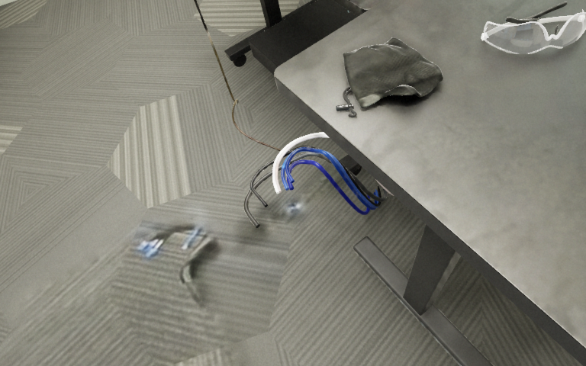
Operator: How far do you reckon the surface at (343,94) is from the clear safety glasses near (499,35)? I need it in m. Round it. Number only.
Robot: 0.2
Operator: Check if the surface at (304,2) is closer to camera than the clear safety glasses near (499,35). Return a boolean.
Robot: false
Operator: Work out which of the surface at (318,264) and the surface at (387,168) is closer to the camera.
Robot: surface at (387,168)
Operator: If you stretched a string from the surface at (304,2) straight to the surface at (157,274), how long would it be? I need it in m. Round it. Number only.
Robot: 1.6
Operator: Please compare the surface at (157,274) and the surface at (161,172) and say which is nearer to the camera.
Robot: surface at (157,274)
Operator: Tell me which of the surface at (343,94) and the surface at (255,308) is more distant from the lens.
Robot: surface at (255,308)
